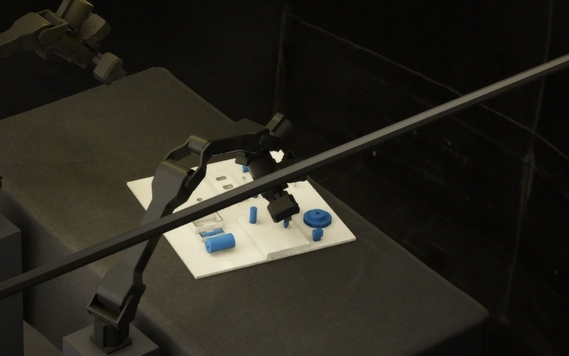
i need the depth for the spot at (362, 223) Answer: 4.53 m
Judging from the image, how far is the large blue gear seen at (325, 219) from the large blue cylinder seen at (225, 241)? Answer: 0.25 m
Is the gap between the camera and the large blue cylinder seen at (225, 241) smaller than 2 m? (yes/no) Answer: no
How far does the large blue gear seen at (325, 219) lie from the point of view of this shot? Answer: 4.50 m
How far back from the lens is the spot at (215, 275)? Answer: 4.34 m
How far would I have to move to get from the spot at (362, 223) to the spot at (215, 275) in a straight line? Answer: 0.38 m
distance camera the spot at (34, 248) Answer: 4.53 m
